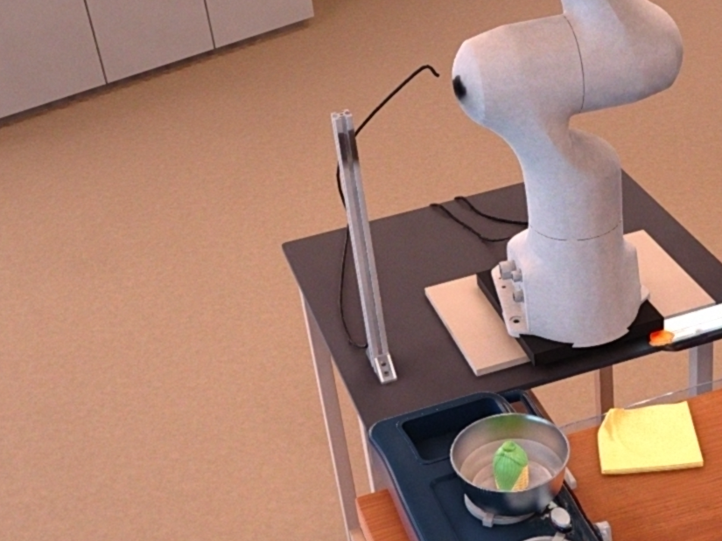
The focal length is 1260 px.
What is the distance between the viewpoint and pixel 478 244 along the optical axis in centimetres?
177.8

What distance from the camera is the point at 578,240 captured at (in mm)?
1437

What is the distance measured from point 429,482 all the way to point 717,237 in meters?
1.944

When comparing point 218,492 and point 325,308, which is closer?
point 325,308

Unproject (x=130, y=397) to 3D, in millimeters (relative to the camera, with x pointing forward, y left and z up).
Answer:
(2809, 506, -280)

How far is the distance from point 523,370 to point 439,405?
0.165 meters

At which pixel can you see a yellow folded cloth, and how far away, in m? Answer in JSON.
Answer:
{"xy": [650, 446], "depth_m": 1.348}

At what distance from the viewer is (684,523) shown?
1251 mm

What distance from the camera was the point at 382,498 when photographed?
4.421 feet

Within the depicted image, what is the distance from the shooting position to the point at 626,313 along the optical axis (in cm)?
150.5

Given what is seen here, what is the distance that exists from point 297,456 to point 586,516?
137.7 centimetres

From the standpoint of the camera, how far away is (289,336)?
2.925 m

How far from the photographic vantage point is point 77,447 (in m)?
2.680

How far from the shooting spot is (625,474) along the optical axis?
1.326 meters

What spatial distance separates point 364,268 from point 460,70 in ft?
0.876

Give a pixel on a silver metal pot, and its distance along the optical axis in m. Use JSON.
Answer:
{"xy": [543, 480], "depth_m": 1.262}

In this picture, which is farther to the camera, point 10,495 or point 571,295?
point 10,495

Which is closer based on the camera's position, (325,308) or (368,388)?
(368,388)

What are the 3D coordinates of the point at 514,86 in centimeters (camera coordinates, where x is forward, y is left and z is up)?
(132.7, -16.1, 19.4)
